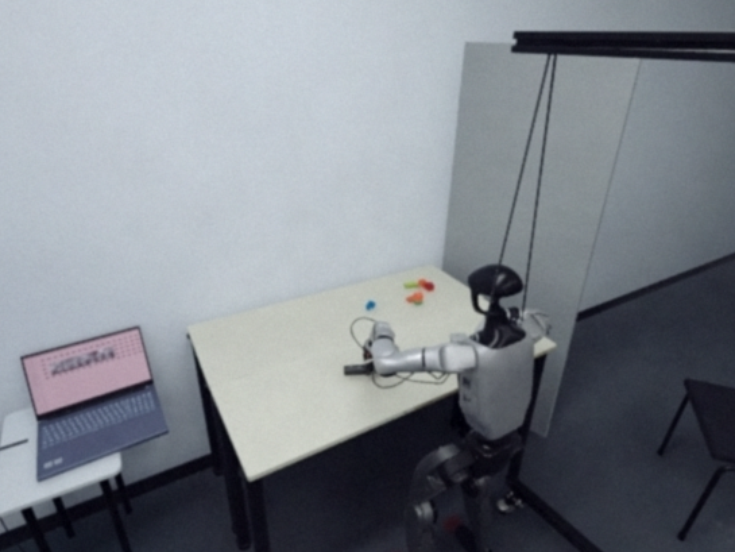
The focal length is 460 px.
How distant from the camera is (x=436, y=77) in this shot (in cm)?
188.9

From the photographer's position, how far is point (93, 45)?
1294mm

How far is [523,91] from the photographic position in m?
1.786

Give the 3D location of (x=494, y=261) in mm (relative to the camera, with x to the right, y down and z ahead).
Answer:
(600, -74, 2148)

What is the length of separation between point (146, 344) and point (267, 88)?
1053 mm

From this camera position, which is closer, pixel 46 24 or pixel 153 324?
pixel 46 24

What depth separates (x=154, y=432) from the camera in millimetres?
1515

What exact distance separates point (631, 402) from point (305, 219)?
6.871 ft

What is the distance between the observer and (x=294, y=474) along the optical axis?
83.71 inches

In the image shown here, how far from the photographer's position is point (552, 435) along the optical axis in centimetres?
235.2

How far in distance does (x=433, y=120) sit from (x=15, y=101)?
146.5cm

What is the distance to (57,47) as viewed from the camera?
125.8 cm

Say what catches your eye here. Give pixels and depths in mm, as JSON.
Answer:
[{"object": "laptop", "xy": [112, 415], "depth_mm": 1578}]

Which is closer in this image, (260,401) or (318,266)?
(260,401)

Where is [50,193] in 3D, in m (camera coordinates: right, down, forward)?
(-0.966, -0.254, 1.398)

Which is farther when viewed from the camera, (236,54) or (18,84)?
(236,54)

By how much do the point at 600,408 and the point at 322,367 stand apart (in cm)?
176.4

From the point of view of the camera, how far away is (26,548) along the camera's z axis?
5.960 feet
